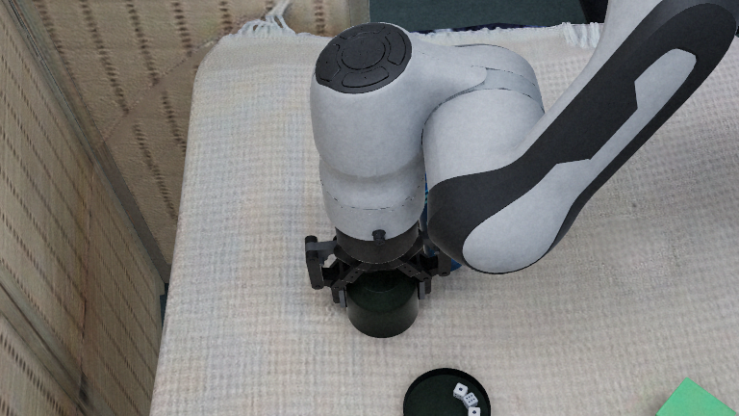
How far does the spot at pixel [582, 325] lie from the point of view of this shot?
886 millimeters
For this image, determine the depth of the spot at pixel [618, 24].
510 millimeters
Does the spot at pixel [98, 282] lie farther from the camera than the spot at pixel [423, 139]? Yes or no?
Yes
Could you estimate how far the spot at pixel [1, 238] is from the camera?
911 millimeters
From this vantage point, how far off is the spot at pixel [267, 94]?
1098 millimeters
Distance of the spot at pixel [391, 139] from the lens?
630 millimeters
